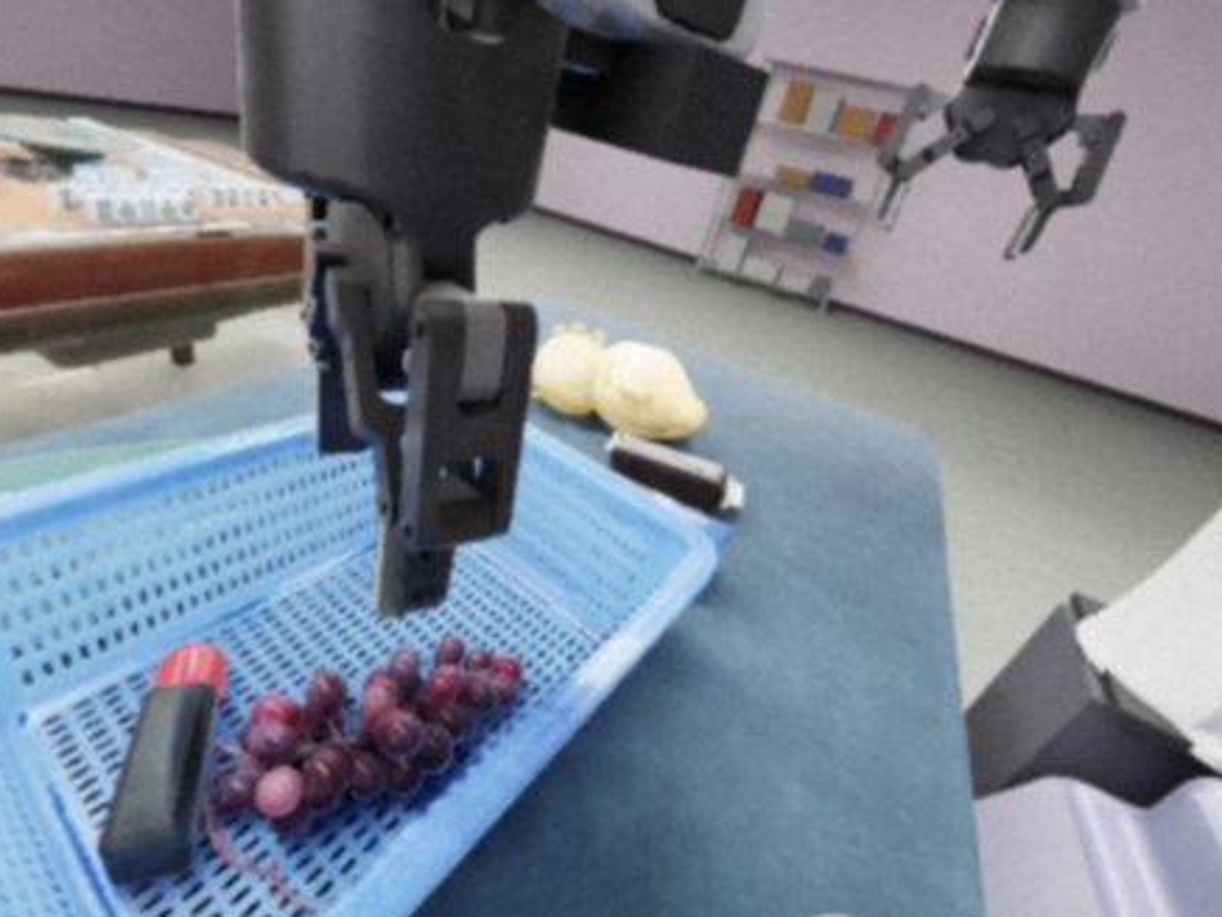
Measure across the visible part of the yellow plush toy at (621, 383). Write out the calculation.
Real size ≈ 9.7 cm
Endpoints: (609, 424), (634, 342)
Size in pixels = √((634 − 609)² + (424 − 342)²) = 86 px
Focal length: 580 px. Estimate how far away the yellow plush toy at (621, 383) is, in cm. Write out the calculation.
Depth = focal length × real size ÷ size in pixels = 580 × 9.7 ÷ 86 = 65.4 cm
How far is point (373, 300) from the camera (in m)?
0.149
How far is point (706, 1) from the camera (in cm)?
14.2
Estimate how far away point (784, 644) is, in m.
0.445
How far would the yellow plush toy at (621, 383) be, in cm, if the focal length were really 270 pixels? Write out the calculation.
Depth = focal length × real size ÷ size in pixels = 270 × 9.7 ÷ 86 = 30.5 cm
